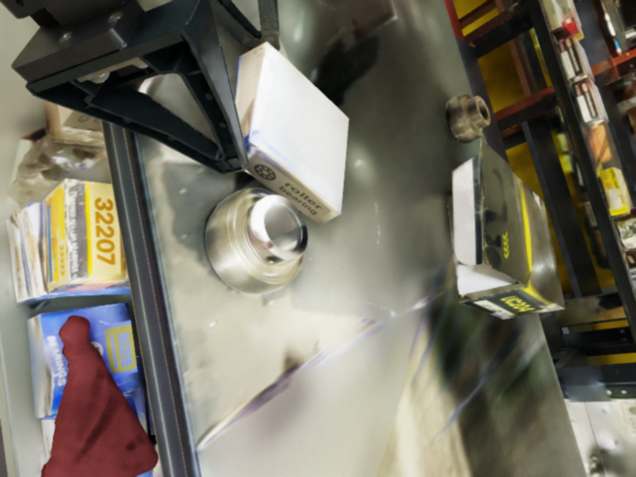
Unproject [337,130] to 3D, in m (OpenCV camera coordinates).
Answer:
(0.011, -0.063, 0.262)

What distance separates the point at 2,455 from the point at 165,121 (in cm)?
57.5

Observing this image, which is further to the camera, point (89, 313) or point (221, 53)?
point (89, 313)

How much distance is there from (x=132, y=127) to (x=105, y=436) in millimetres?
248

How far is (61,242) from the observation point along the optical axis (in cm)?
30.3

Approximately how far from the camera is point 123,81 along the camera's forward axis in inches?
6.40

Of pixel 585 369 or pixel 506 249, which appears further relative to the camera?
pixel 585 369

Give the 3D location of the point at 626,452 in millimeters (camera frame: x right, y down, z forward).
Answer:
(607, 422, 884)

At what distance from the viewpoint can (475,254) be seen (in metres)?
0.302

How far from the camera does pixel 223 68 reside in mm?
157

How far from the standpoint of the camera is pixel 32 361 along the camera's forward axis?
357mm

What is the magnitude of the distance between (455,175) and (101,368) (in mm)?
307

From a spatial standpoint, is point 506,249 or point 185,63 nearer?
point 185,63

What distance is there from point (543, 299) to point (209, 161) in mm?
277

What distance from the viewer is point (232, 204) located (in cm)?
19.0

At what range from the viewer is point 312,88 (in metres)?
0.254

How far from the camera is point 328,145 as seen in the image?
253 mm
